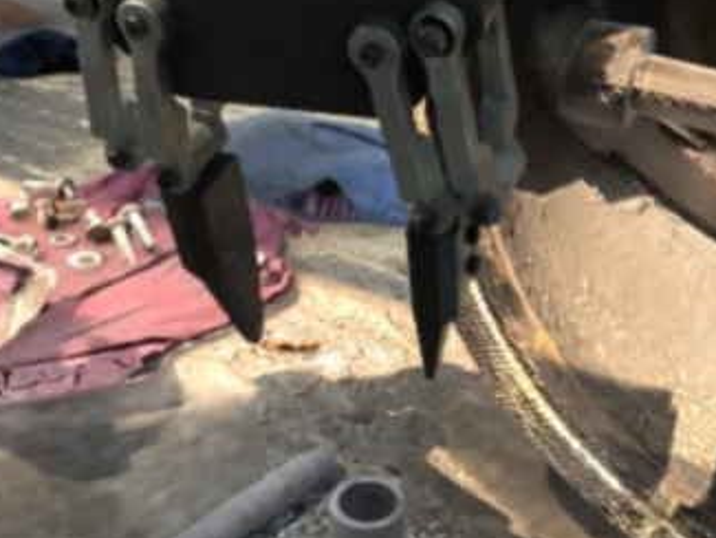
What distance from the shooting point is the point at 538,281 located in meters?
0.408

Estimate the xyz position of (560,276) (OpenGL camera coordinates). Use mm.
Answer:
(92, -4, -415)

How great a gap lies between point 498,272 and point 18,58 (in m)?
0.750

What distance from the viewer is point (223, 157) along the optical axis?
0.255m

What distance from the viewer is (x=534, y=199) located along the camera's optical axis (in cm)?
41.6

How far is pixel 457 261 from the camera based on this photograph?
0.738 feet

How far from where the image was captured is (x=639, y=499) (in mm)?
371

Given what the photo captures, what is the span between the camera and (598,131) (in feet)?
1.390

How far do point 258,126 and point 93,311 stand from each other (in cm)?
25.8

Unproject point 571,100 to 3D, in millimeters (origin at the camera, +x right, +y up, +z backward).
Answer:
(94, 74, -407)

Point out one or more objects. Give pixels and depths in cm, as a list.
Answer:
- dark blue cloth (20, 56): 99.0 cm

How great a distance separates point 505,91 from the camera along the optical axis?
0.216 metres

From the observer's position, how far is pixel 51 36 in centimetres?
99.6

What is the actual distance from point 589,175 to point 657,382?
3.89 inches

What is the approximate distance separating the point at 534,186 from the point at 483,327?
0.071m
